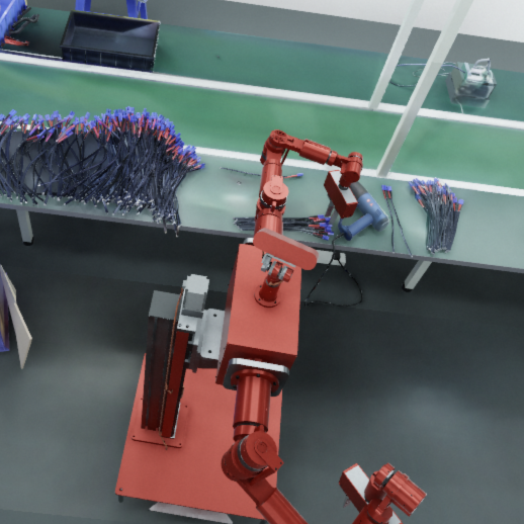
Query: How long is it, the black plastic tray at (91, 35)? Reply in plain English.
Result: Roughly 1.3 feet at its longest.
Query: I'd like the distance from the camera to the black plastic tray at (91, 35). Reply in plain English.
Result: Maybe 9.2 feet.
